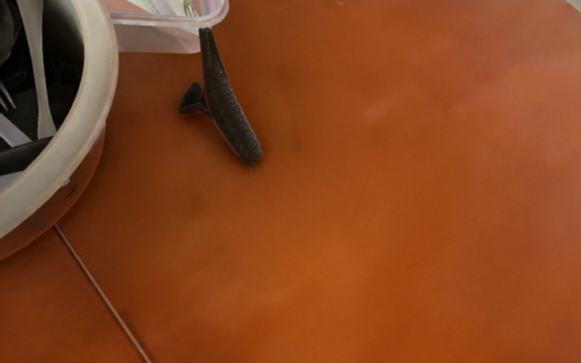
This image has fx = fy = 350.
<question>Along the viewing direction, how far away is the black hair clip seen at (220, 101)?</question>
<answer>~27.9 centimetres.</answer>
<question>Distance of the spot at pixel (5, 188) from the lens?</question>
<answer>~17.5 centimetres.</answer>
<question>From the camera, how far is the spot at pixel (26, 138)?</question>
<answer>~22.3 centimetres.</answer>
